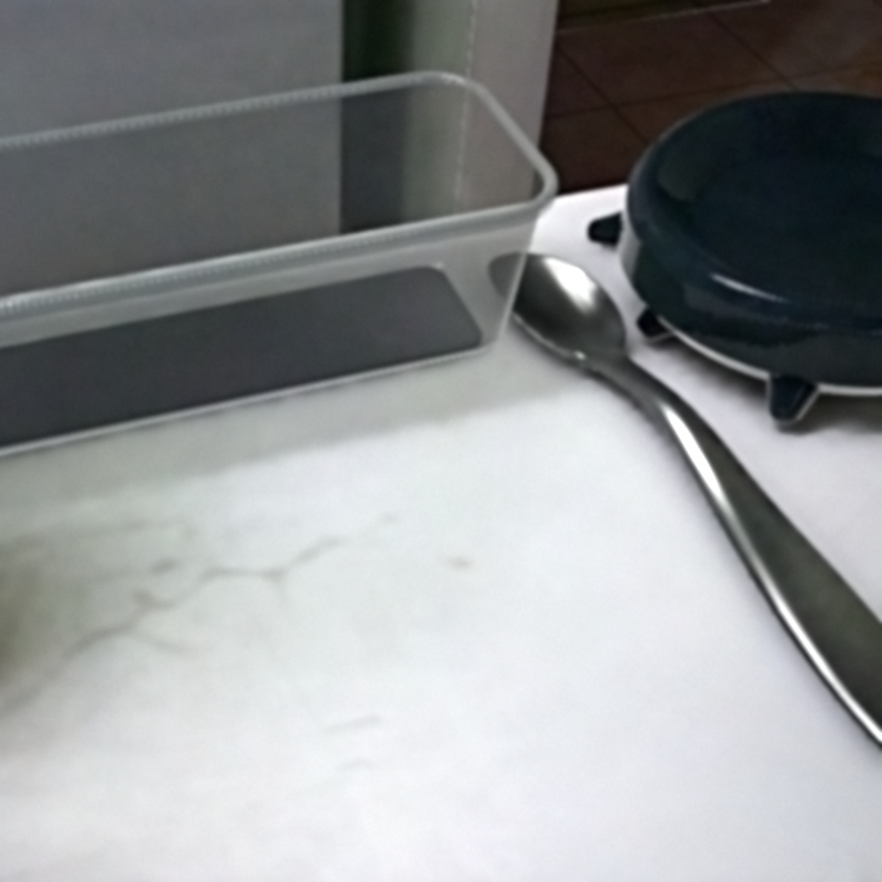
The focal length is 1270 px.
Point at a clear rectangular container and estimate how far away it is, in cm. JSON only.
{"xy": [368, 239], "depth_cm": 32.6}
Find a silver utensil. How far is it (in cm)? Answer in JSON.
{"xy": [824, 637], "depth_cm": 30.5}
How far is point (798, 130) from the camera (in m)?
0.42
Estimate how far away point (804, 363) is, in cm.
34.9
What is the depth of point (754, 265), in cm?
37.5
